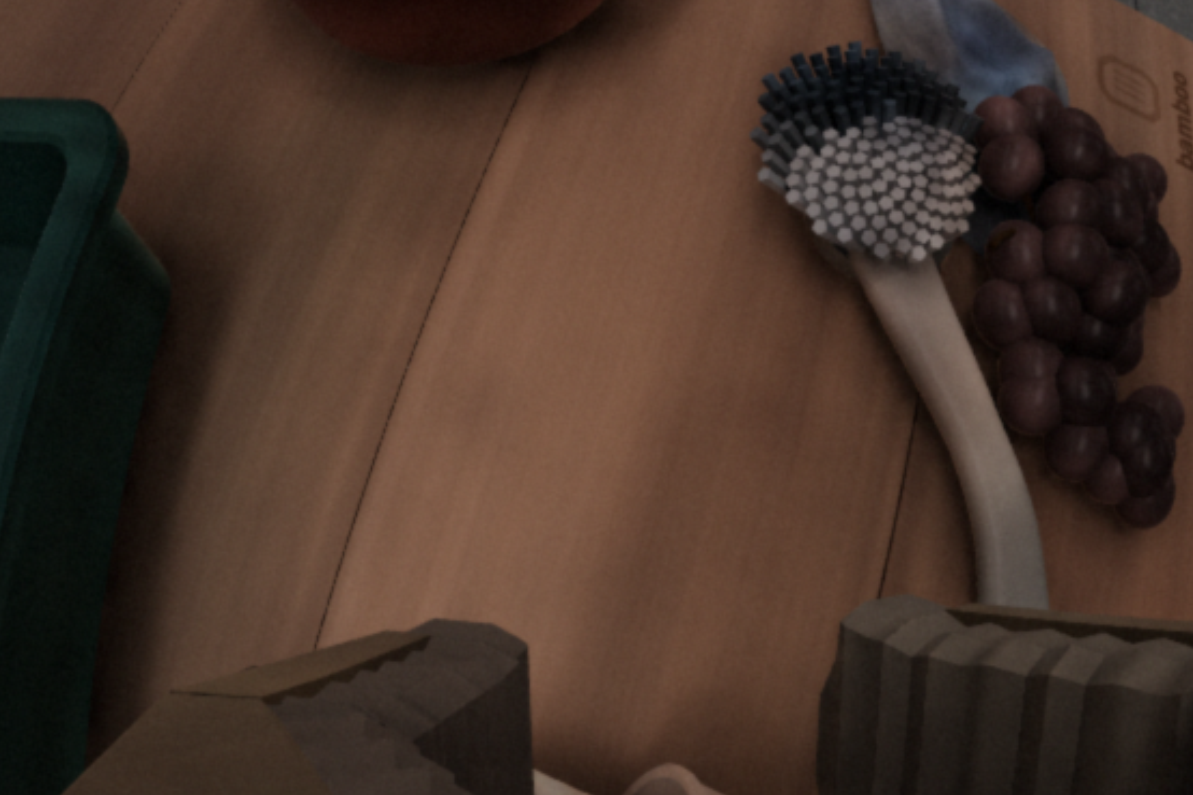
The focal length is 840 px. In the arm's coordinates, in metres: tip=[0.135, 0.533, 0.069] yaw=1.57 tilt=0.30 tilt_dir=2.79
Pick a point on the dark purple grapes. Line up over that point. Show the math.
Dark purple grapes: pixel (1095, 285)
Going straight down, the gripper lands at: (605, 683)
Offset right in the picture ≈ 0.145 m
Offset up in the picture ≈ 0.113 m
Picture right, in the arm's axes = (cos(yaw), sin(yaw)) = (cos(1.57), sin(1.57)) = (0.001, 1.000)
Picture up, in the arm's axes = (-sin(yaw), cos(yaw)) = (-1.000, 0.001)
Move = offset right × picture right + offset up × picture up = 0.145 × (0.001, 1.000) + 0.113 × (-1.000, 0.001) = (-0.113, 0.145) m
Goal = tip + move = (0.135, 0.533) + (-0.113, 0.145) = (0.022, 0.678) m
Distance to move = √((-0.113)² + 0.145²) = 0.184 m
Already lined up (within 0.02 m)? 0.184 ≥ 0.02, so no
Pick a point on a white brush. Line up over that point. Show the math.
White brush: pixel (845, 143)
Going straight down, the gripper lands at: (605, 683)
Offset right in the picture ≈ 0.063 m
Offset up in the picture ≈ 0.147 m
Picture right, in the arm's axes = (cos(yaw), sin(yaw)) = (cos(1.57), sin(1.57)) = (0.001, 1.000)
Picture up, in the arm's axes = (-sin(yaw), cos(yaw)) = (-1.000, 0.001)
Move = offset right × picture right + offset up × picture up = 0.063 × (0.001, 1.000) + 0.147 × (-1.000, 0.001) = (-0.147, 0.063) m
Goal = tip + move = (0.135, 0.533) + (-0.147, 0.063) = (-0.012, 0.596) m
Distance to move = √((-0.147)² + 0.063²) = 0.160 m
Already lined up (within 0.02 m)? 0.160 ≥ 0.02, so no
